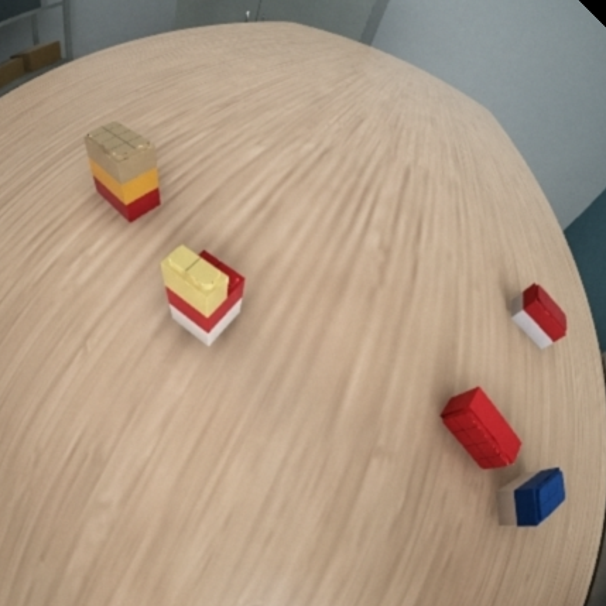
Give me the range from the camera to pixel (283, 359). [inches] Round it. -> 4 inches
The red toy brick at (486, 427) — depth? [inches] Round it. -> 3 inches
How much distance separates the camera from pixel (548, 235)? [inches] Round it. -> 9 inches
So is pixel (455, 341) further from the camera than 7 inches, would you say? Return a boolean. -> false
